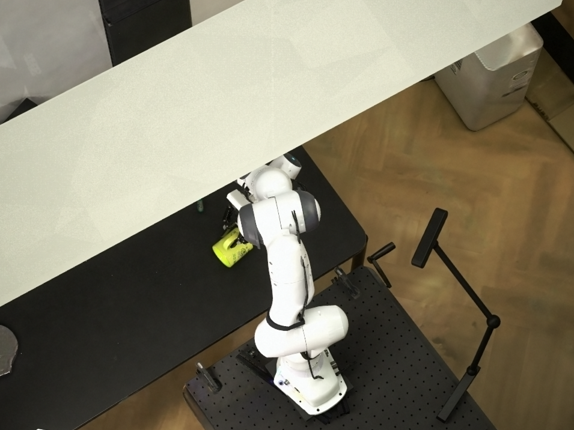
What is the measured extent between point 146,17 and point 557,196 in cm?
169.5

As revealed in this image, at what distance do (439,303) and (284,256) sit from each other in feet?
5.35

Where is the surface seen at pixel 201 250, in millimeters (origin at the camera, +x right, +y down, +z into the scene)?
(-267, 110, 4536)

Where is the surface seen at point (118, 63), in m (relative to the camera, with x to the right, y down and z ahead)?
(-0.583, -0.526, 5.026)

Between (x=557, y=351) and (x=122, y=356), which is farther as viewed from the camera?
(x=557, y=351)

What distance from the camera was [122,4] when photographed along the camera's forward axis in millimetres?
4698

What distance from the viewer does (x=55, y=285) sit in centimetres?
448.7

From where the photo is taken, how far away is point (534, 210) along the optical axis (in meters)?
5.41

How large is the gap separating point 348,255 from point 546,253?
1112mm

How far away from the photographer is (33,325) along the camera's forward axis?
4439mm

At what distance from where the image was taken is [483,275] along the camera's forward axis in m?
5.31

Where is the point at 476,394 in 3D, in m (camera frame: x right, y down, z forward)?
(0.671, 0.638, 5.140)

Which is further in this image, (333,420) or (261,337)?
(333,420)

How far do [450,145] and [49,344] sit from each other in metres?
1.85

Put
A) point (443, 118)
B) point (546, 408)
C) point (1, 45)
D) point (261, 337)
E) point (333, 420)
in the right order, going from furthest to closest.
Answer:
point (443, 118)
point (546, 408)
point (1, 45)
point (333, 420)
point (261, 337)

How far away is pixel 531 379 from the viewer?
203.26 inches

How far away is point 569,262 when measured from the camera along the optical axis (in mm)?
5331

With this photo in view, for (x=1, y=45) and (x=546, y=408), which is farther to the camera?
(x=546, y=408)

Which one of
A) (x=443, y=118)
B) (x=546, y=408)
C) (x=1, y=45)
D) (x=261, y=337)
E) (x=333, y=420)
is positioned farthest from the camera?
(x=443, y=118)

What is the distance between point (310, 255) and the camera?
4532mm

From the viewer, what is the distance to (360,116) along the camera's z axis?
5.55m

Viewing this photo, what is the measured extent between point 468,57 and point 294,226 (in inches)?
63.75

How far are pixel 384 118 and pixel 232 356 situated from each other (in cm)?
157.5
